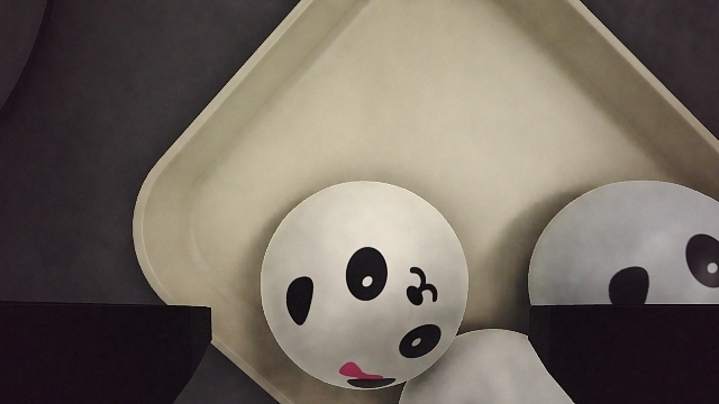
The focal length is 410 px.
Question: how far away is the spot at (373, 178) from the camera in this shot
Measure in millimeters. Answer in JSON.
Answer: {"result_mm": 152}

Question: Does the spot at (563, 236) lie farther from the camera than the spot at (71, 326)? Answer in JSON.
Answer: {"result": true}

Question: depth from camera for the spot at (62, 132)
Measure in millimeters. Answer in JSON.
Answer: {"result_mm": 154}

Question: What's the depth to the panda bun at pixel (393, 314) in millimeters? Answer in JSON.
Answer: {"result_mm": 110}

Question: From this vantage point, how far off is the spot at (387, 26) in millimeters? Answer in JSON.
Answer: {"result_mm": 148}

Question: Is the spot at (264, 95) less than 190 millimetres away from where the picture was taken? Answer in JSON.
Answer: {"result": true}

